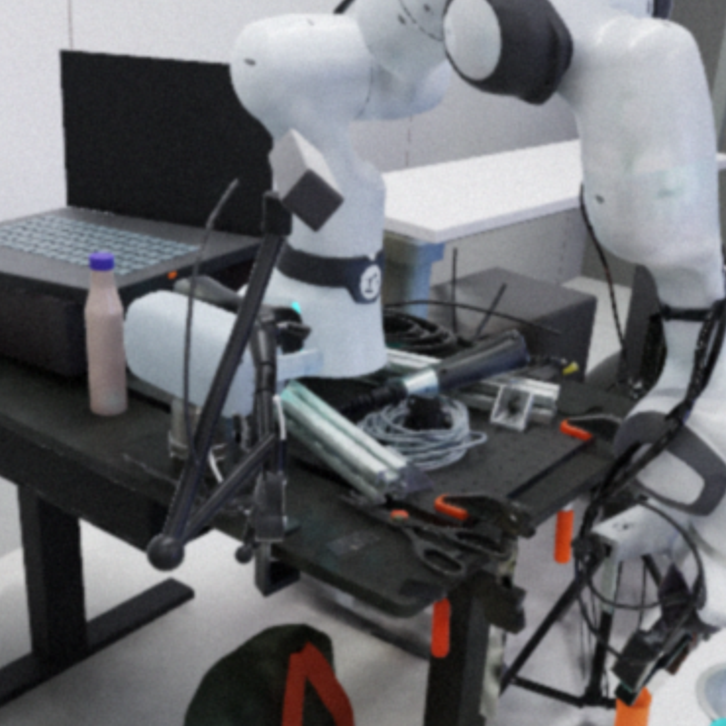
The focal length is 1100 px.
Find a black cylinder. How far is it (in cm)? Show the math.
Pixel: (464, 363)
Edge pixels: (353, 415), (525, 346)
Apparent span = √((525 − 353)² + (415 − 346)²) = 185 px
True span ≈ 22.5 cm
Depth = focal length × true span ÷ apparent span = 1100 × 22.5 ÷ 185 = 133.8 cm
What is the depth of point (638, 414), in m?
0.985
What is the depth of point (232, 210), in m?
1.570
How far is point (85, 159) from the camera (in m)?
1.668
